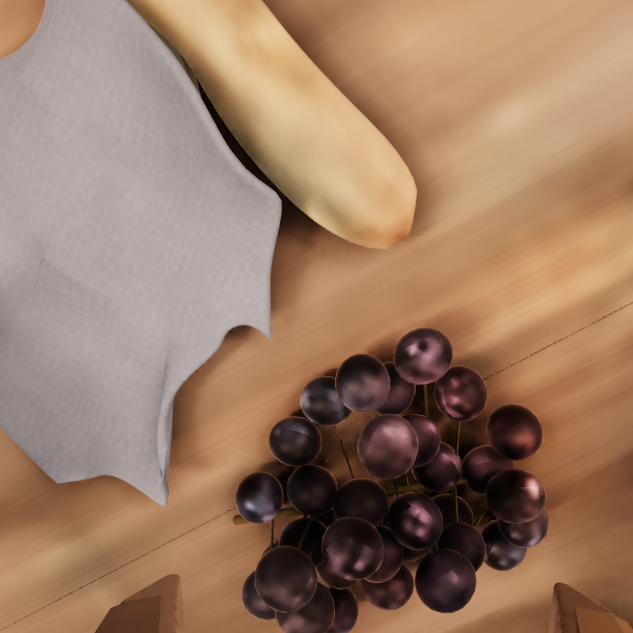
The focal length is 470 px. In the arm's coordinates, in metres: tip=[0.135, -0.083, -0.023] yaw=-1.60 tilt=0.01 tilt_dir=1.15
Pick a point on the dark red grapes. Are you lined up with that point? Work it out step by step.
Dark red grapes: at (393, 450)
Where the gripper would land: (366, 548)
Gap right in the picture ≈ 0.008 m
Gap up in the picture ≈ 0.044 m
Picture right, in the arm's axes = (cos(yaw), sin(yaw)) = (cos(-1.60), sin(-1.60)) = (-0.029, -1.000)
Picture up, in the arm's axes = (-sin(yaw), cos(yaw)) = (1.000, -0.029)
Move = gap right × picture right + gap up × picture up = 0.008 × (-0.029, -1.000) + 0.044 × (1.000, -0.029) = (0.044, -0.009) m
Target = tip + move = (0.135, -0.083) + (0.044, -0.009) = (0.179, -0.092) m
Distance to move = √(0.044² + (-0.009)²) = 0.045 m
Lined up (within 0.02 m)? 0.045 ≥ 0.02, so no
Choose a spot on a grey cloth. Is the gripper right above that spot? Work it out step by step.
Grey cloth: at (123, 235)
Where the gripper would land: (366, 548)
Gap right in the picture ≈ -0.079 m
Gap up in the picture ≈ 0.106 m
Picture right, in the arm's axes = (cos(yaw), sin(yaw)) = (cos(-1.60), sin(-1.60)) = (-0.029, -1.000)
Picture up, in the arm's axes = (-sin(yaw), cos(yaw)) = (1.000, -0.029)
Move = gap right × picture right + gap up × picture up = -0.079 × (-0.029, -1.000) + 0.106 × (1.000, -0.029) = (0.108, 0.076) m
Target = tip + move = (0.135, -0.083) + (0.108, 0.076) = (0.243, -0.007) m
Distance to move = √(0.108² + 0.076²) = 0.132 m
Lined up (within 0.02 m)? 0.132 ≥ 0.02, so no
